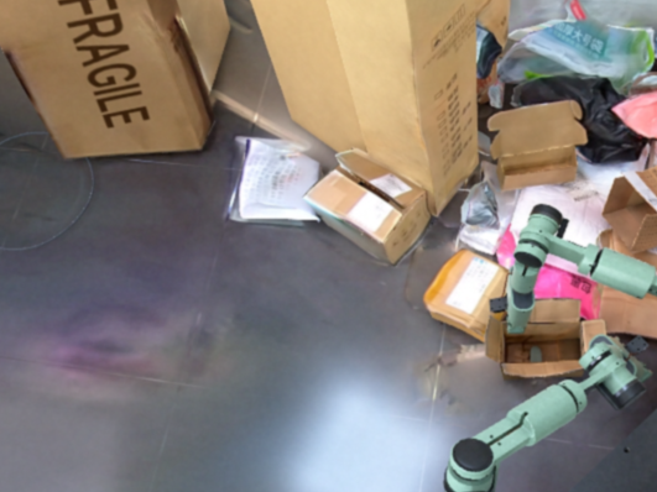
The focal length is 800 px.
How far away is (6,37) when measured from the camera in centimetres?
193.5

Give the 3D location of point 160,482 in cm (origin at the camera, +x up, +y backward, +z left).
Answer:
(-53.0, -179.7, 37.6)

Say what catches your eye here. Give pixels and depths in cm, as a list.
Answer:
- open cardboard mailer box (542,144): 192.6 cm
- small cardboard box (397,215): 183.6 cm
- white mailer (265,198): 205.9 cm
- tall printed cardboard box (421,56): 144.5 cm
- black plastic bag (604,141): 190.9 cm
- brown cardboard box (651,231): 173.5 cm

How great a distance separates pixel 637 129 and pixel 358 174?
651 mm

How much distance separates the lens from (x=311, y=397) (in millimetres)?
1828

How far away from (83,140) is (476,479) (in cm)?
148.3

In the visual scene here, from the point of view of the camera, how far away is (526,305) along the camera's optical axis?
4.951 ft

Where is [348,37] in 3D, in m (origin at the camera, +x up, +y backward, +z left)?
(0.392, -1.517, -0.038)

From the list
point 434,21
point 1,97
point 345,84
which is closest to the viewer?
point 434,21

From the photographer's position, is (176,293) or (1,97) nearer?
(176,293)

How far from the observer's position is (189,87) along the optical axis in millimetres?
2061

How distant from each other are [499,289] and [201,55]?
1.042 meters

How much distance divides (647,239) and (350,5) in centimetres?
85.4

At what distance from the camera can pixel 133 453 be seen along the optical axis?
6.035ft

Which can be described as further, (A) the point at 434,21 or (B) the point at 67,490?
(B) the point at 67,490

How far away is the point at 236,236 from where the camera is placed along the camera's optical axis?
2.052 m

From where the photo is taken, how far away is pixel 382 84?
5.172ft

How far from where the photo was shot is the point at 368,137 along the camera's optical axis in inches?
72.45
